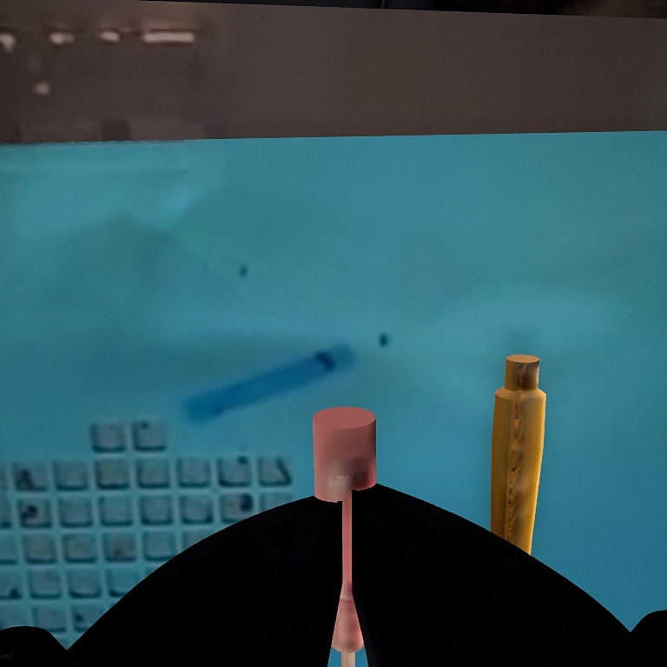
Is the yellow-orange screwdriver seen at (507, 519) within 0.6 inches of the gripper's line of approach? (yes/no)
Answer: No
